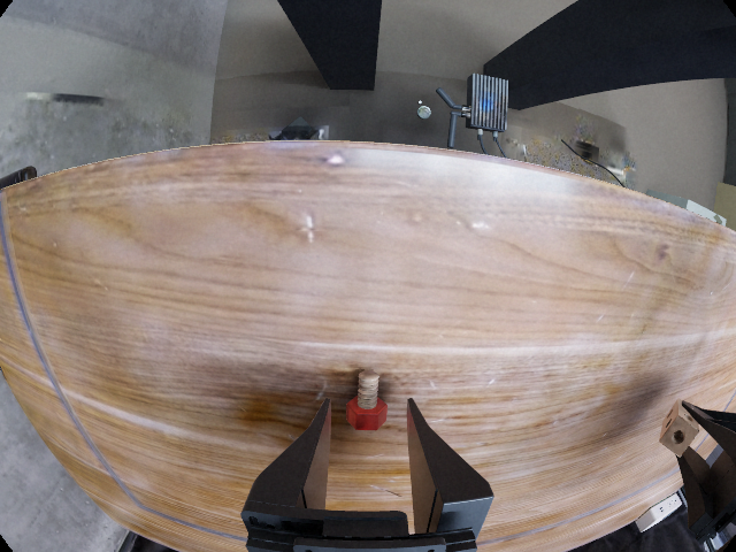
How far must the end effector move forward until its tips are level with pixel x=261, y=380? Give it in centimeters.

about 1.9 cm

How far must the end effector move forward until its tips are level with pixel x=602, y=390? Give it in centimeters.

about 2.4 cm

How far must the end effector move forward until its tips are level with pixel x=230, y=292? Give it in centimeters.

about 0.7 cm

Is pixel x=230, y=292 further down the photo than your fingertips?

no

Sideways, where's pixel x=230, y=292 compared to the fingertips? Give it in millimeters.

77 mm left

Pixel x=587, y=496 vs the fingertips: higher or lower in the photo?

lower

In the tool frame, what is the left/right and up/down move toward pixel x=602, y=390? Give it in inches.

7.7 in right, then 1.0 in down

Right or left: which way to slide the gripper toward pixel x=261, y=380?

left

